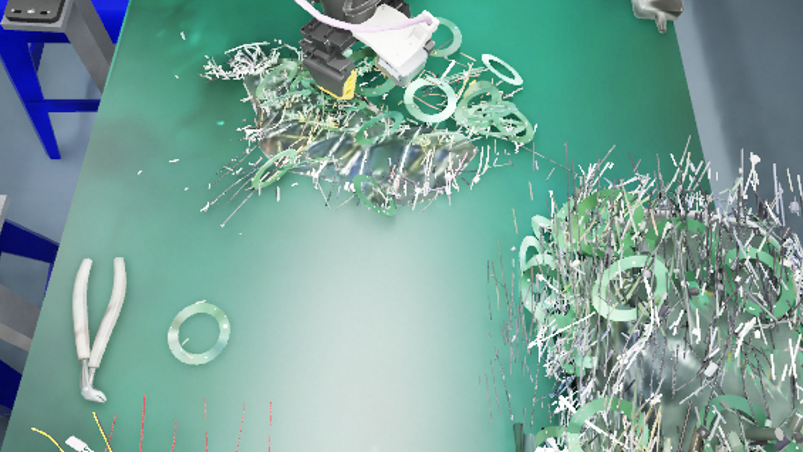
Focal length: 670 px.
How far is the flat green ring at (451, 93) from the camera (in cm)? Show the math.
Actual span ≈ 5.8 cm
Edge pixels: (427, 78), (448, 117)
Apparent span = √((448 − 427)² + (117 − 78)²) = 44 px
Depth = focal length × actual span ÷ apparent span = 670 × 5.8 ÷ 44 = 88.3 cm
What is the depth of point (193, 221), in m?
0.817
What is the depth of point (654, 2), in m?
1.013
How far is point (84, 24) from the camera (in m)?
1.053
